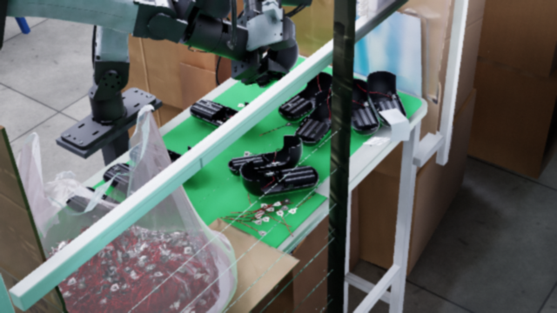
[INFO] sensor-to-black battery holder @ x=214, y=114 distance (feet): 5.0
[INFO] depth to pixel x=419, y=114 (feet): 5.0
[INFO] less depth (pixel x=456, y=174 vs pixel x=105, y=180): pixel x=105, y=180
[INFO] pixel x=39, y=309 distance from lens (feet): 2.9
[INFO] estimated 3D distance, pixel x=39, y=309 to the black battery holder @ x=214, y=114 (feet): 2.3
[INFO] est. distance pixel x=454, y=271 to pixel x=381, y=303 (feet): 0.8
